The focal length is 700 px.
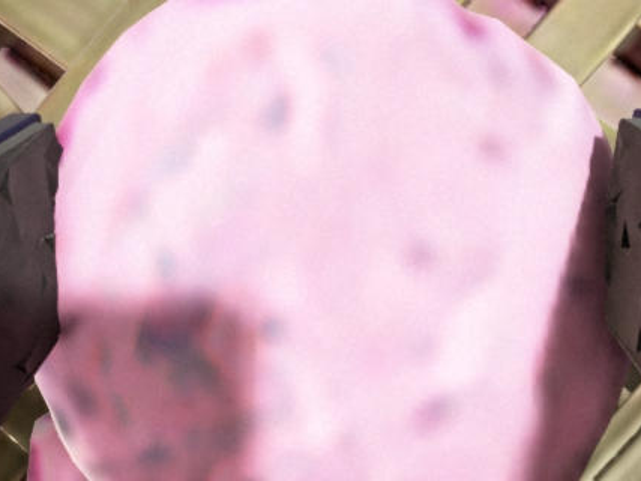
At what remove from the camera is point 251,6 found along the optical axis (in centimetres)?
8.6

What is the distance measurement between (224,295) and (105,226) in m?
0.02

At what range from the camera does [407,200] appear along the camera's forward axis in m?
0.09

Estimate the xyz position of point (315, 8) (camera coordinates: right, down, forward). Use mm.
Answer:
(-1, -28, 86)

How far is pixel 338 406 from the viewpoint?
8.5cm

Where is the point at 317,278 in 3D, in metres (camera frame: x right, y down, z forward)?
(0.000, 0.005, 0.085)

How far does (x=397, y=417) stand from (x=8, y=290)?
0.05 m

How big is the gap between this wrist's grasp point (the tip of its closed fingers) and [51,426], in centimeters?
8.7

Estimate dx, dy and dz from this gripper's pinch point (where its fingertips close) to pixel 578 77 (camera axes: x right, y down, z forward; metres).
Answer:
(0.051, -0.030, 0.055)

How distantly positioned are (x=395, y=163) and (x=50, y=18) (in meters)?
0.09

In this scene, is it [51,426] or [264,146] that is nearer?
[264,146]

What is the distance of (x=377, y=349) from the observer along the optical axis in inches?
3.34

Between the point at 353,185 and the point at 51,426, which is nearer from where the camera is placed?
the point at 353,185

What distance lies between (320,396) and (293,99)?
0.118ft

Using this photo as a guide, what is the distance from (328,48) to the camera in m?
0.09

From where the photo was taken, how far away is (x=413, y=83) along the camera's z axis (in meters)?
0.09

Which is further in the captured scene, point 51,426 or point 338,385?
point 51,426

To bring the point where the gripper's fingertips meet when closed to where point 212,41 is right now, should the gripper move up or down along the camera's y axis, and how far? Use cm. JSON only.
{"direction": "up", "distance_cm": 2.1}

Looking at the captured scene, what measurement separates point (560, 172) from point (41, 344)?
0.215 feet

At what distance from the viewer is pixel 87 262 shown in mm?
84

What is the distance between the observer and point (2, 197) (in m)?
0.07

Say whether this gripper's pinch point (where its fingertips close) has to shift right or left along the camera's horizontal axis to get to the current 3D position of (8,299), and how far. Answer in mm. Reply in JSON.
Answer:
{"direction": "left", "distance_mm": 34}

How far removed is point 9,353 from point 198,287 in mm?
22

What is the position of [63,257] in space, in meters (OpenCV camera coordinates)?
(-0.031, 0.002, 0.085)

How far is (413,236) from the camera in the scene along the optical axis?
0.09m
